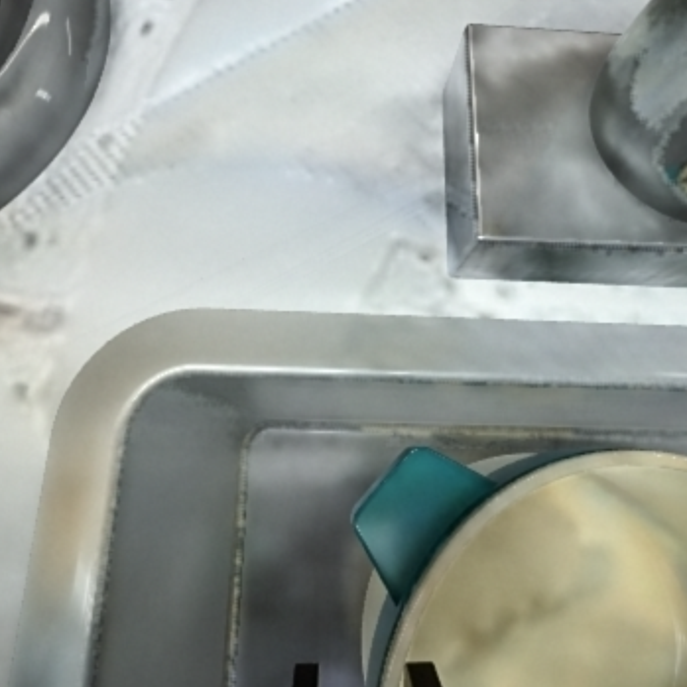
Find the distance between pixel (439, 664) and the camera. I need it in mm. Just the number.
130
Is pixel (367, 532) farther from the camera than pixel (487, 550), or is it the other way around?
pixel (487, 550)
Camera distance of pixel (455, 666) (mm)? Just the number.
130
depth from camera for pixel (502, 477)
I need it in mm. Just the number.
98
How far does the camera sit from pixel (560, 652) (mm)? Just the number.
133
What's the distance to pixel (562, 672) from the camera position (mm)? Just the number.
132
